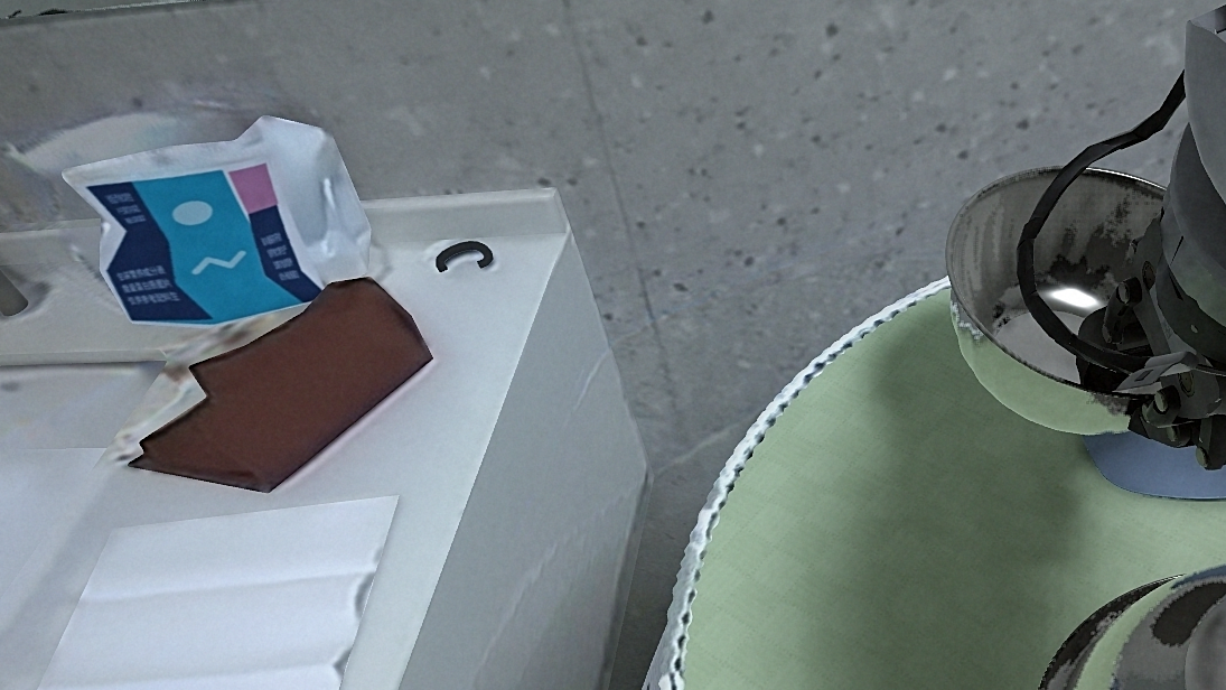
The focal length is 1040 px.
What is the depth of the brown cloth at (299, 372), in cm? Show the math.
Real span: about 22.7 cm
Opposite edges: (174, 474), (391, 297)
Apparent span = sqrt((391 - 174)^2 + (474 - 297)^2) = 280 px
Depth = focal length * real span / apparent span = 1040 * 22.7 / 280 = 84.3 cm
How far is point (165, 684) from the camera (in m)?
0.669
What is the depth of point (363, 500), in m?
0.753
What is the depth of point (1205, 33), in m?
0.211
